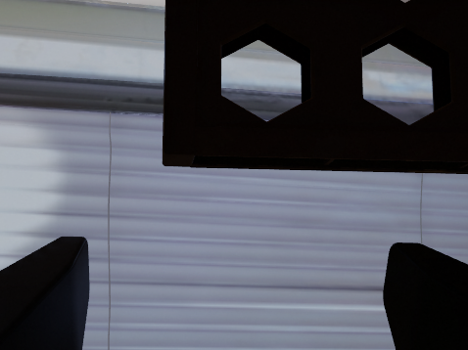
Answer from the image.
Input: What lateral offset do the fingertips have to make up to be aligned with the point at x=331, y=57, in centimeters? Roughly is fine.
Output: Roughly 3 cm right for the point at x=331, y=57.
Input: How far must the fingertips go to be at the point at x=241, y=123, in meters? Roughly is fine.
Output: About 0.07 m from the point at x=241, y=123.
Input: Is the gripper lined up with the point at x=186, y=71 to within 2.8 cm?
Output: Yes
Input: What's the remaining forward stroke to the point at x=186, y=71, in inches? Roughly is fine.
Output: 3 in forward.
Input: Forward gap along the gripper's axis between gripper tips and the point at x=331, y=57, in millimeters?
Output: 75 mm more.
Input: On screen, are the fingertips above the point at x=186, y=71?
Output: No.
